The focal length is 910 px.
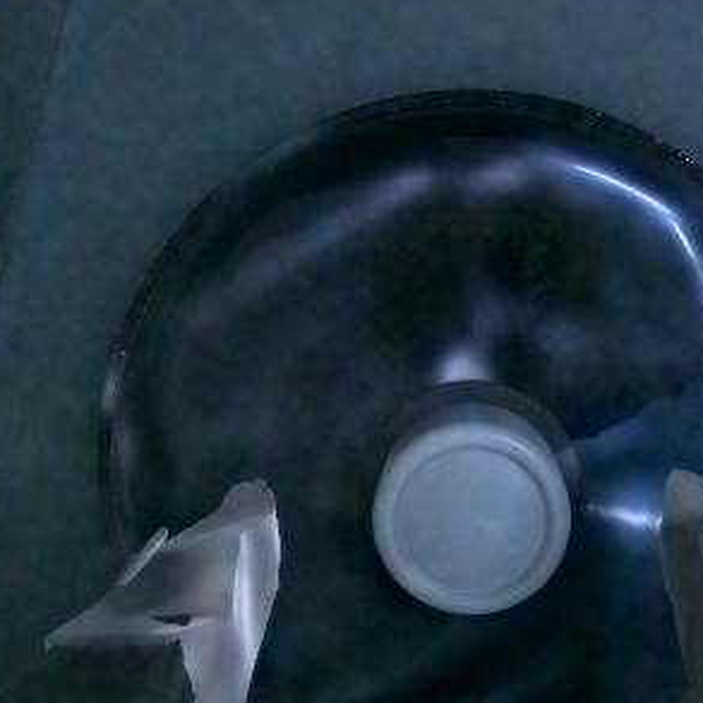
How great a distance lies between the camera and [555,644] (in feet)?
0.448

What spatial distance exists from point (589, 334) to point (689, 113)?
0.040 m

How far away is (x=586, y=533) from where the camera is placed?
0.133m

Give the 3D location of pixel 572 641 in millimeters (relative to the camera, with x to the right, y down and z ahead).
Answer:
(33, 43, 136)

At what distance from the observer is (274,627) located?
142 millimetres

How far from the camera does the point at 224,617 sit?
98 millimetres

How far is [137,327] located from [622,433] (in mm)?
73

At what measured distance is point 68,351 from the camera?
15.4 cm

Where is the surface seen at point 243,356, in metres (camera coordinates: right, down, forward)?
(-0.015, 0.000, 0.135)

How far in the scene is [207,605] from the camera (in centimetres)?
9.9

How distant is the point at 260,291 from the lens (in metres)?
0.133

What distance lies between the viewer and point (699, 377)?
127mm

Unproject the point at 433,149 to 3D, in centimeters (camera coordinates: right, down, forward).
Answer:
(1.2, -2.9, 12.8)

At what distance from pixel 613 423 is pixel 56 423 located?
89 millimetres

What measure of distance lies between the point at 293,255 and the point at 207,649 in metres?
0.056

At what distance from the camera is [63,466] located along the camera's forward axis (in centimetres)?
15.7
